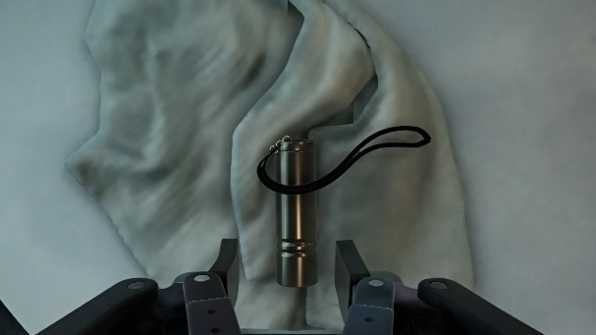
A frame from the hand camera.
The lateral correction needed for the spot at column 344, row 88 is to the right.
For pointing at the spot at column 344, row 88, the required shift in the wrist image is up.
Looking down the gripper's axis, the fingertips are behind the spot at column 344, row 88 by 4.5 in.
